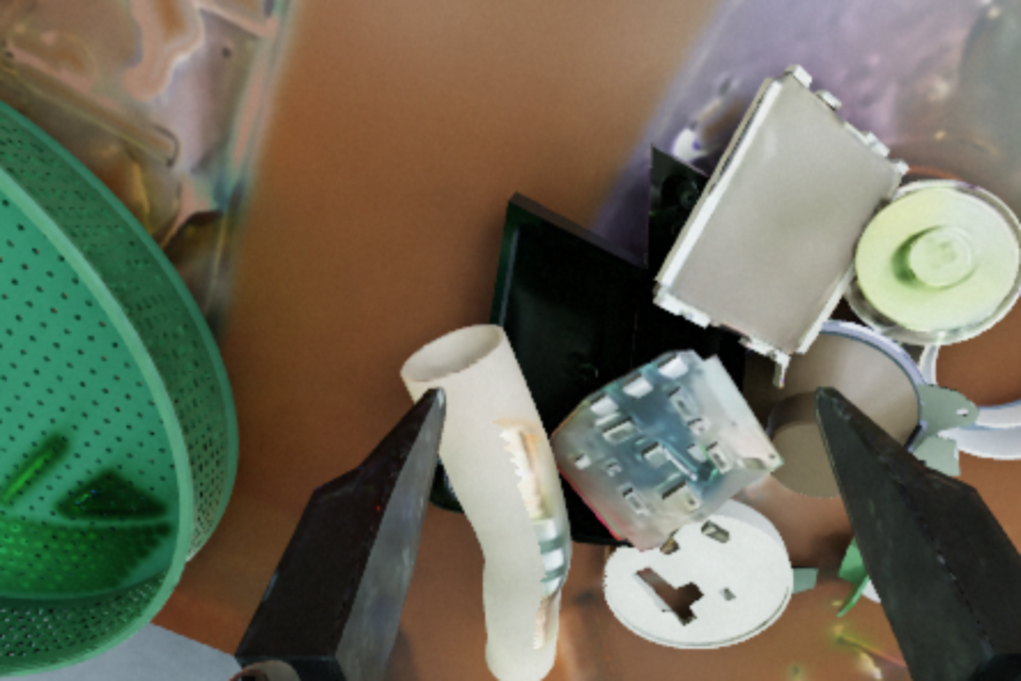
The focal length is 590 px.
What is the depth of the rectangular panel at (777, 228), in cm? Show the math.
Physical span ~ 7.1 cm
Edges: (717, 326), (845, 119)
Span in the image = sqrt((845 - 717)**2 + (326 - 119)**2) = 243 px
Distance from the camera = focal length * physical span / span in the image = 590 * 7.1 / 243 = 17.2 cm
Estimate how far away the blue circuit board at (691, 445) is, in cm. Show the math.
Physical span ~ 6.7 cm
Edges: (591, 510), (750, 409)
Span in the image = sqrt((750 - 591)**2 + (510 - 409)**2) = 188 px
Distance from the camera = focal length * physical span / span in the image = 590 * 6.7 / 188 = 21.0 cm
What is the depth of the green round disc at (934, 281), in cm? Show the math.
Physical span ~ 5.3 cm
Edges: (914, 345), (967, 184)
Span in the image = sqrt((967 - 914)**2 + (345 - 184)**2) = 169 px
Distance from the camera = focal length * physical span / span in the image = 590 * 5.3 / 169 = 18.5 cm
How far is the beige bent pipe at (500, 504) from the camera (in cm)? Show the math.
Physical span ~ 3.0 cm
Edges: (466, 515), (561, 487)
Span in the image = sqrt((561 - 466)**2 + (515 - 487)**2) = 99 px
Distance from the camera = focal length * physical span / span in the image = 590 * 3.0 / 99 = 17.9 cm
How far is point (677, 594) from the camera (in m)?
0.279
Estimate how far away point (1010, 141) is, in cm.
18.8
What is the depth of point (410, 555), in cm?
10.2
